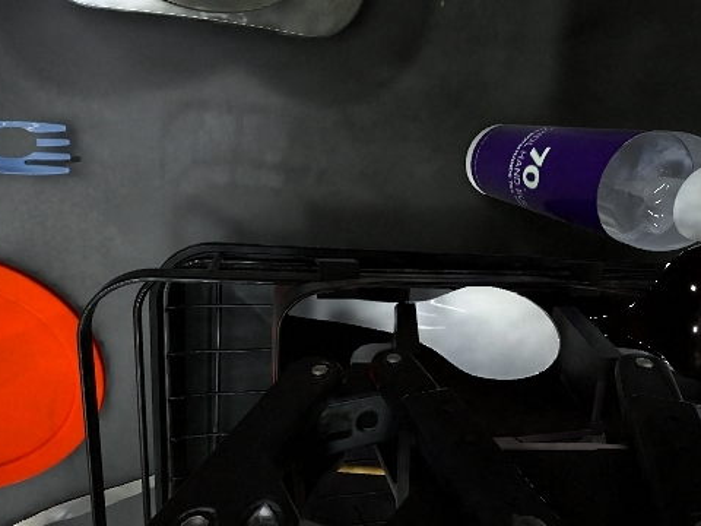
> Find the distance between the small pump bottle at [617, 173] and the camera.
about 17.2cm
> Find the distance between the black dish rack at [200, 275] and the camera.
about 16.6cm
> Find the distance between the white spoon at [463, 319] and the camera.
about 17.6cm
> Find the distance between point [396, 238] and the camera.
about 30.9cm
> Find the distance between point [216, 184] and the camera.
about 27.7cm
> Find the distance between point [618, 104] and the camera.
about 31.0cm
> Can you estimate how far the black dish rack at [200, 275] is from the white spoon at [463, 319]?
about 9.9cm
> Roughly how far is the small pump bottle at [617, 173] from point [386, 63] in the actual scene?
about 15.5cm
